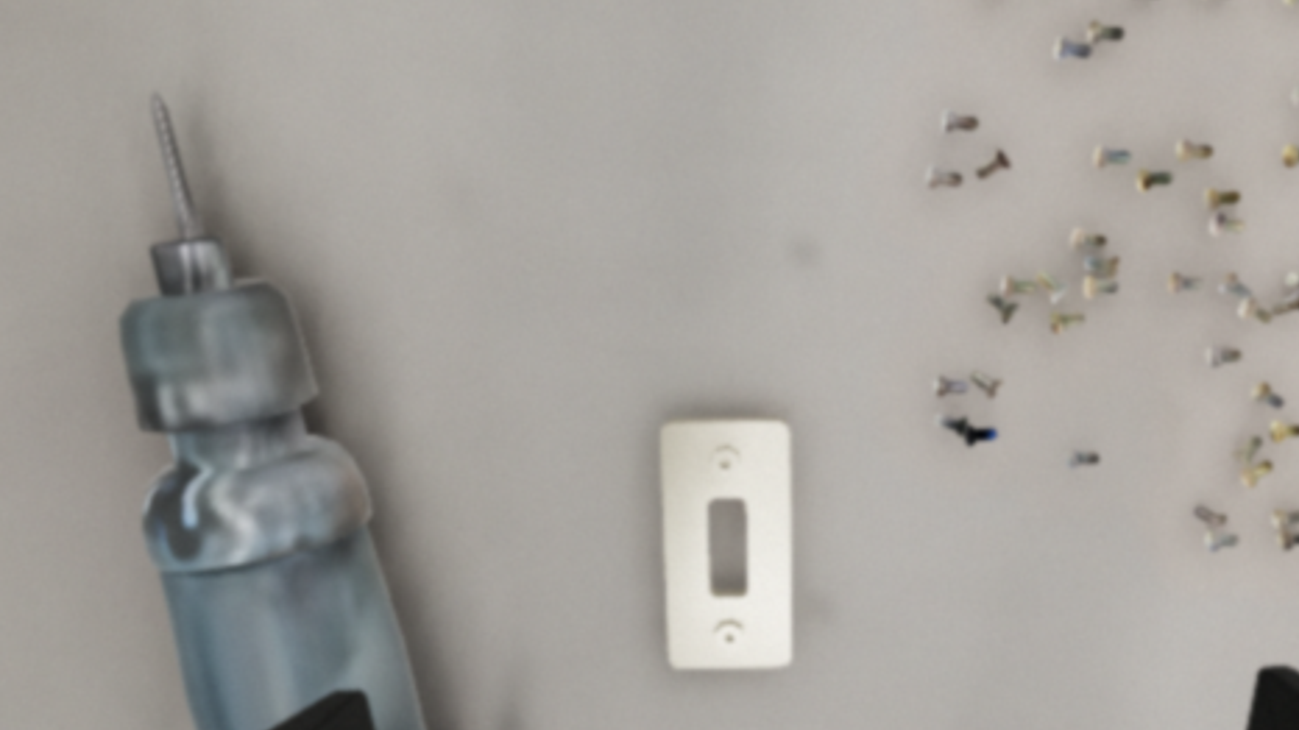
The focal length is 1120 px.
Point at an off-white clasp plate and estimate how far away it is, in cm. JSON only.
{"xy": [703, 633], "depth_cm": 20.4}
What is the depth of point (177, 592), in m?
0.171
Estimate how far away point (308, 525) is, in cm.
17.1
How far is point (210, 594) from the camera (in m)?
0.169
